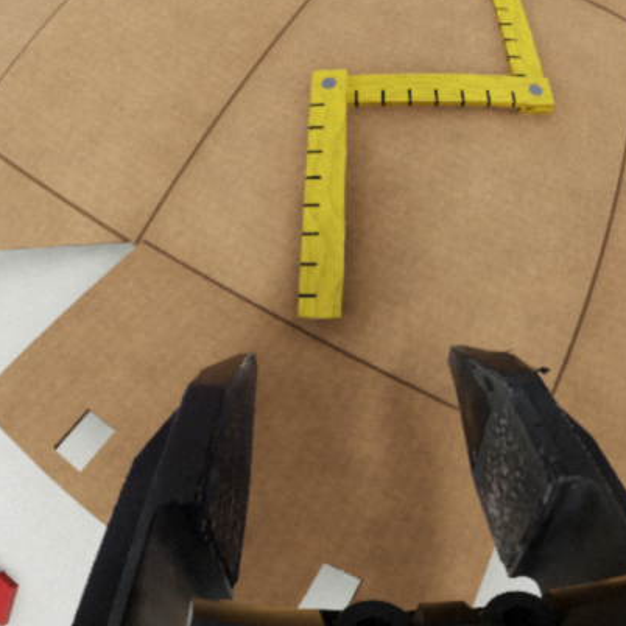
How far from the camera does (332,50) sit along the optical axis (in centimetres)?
19.3

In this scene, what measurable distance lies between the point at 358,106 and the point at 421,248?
2.83 inches

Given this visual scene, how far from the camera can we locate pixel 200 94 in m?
0.188

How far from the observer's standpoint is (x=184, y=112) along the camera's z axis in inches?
7.35

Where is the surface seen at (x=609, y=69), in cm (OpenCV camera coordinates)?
(15.8, -12.3, 17.4)

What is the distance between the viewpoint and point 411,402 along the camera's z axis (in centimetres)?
16.0

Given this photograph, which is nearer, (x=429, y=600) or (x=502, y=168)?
(x=429, y=600)

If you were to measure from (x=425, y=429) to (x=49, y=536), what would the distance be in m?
0.179

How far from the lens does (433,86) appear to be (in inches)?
6.93

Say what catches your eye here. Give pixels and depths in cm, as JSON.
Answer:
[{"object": "ruler", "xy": [313, 274], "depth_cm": 16.6}]

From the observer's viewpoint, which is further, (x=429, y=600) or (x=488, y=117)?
(x=488, y=117)

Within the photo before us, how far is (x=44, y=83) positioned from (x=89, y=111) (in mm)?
28

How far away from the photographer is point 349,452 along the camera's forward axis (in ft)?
0.476

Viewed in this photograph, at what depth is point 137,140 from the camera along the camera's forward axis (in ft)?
0.594

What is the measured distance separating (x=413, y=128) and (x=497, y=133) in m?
0.039

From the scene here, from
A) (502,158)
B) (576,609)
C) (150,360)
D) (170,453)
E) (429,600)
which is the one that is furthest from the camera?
(502,158)

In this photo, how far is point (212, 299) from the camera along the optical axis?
0.174 meters

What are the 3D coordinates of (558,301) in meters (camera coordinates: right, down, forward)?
(0.098, -0.002, 0.162)
